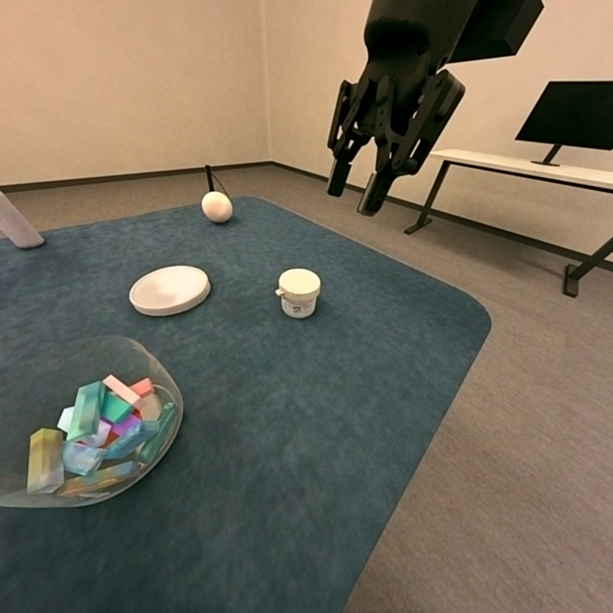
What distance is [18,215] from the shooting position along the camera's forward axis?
35.0cm

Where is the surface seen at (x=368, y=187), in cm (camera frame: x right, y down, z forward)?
(6.2, -11.8, 20.3)

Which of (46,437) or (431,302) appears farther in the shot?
(431,302)

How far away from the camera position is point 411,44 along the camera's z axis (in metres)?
0.15

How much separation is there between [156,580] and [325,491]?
114mm

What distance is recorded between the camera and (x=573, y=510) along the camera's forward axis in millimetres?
718

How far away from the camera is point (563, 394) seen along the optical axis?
103.2 centimetres

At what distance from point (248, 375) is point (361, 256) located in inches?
12.67

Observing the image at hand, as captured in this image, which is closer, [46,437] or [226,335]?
[46,437]

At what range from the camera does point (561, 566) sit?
62.4cm

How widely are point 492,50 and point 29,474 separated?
471 mm

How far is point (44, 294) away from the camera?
292mm

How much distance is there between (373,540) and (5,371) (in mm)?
375

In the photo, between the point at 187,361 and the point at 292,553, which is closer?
the point at 292,553

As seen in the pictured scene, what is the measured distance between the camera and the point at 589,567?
626 mm

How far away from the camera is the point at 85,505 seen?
146 mm

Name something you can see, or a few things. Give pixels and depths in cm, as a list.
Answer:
- white ball (219, 208): 45.7 cm
- muted teal block (89, 405): 16.2 cm
- light peach block (117, 389): 18.0 cm

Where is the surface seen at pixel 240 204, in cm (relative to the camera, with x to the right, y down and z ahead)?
(-19.4, -30.0, 60.0)
